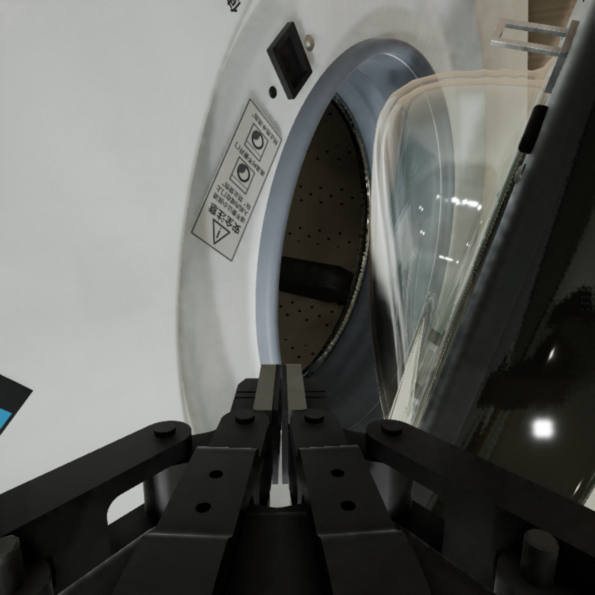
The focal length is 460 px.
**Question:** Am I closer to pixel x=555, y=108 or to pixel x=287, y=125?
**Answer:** Between pixel x=555, y=108 and pixel x=287, y=125, my fingertips are closest to pixel x=555, y=108.

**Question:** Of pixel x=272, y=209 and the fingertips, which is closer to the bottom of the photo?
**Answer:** The fingertips are closer to the bottom edge than pixel x=272, y=209.

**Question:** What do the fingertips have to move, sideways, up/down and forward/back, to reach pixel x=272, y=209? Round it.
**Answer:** Seen from the gripper's frame, the fingertips reach pixel x=272, y=209 by moving 1 cm to the left, 6 cm up and 12 cm forward.

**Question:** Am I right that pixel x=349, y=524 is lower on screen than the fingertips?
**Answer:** Yes.

